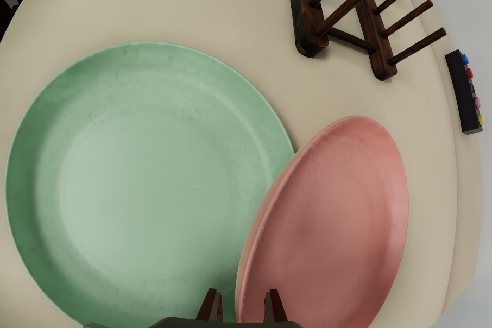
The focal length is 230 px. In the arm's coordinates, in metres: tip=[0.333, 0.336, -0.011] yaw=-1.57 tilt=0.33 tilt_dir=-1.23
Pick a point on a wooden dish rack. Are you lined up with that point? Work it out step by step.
Wooden dish rack: at (377, 46)
Where the gripper would land: (240, 305)
Error right in the picture: about 0.166 m
Error up in the picture: about 0.208 m
Picture right, in the arm's axes = (cos(yaw), sin(yaw)) = (cos(-1.57), sin(-1.57)) = (0.001, -1.000)
Picture up, in the arm's axes = (-sin(yaw), cos(yaw)) = (1.000, 0.001)
Move = error right * picture right + error up * picture up = 0.166 * (0.001, -1.000) + 0.208 * (1.000, 0.001) = (0.208, -0.166) m
New position = tip + move = (0.333, 0.336) + (0.208, -0.166) = (0.541, 0.170) m
Distance to move = sqrt(0.208^2 + (-0.166)^2) = 0.266 m
Lined up (within 0.02 m)? 0.266 >= 0.02, so no
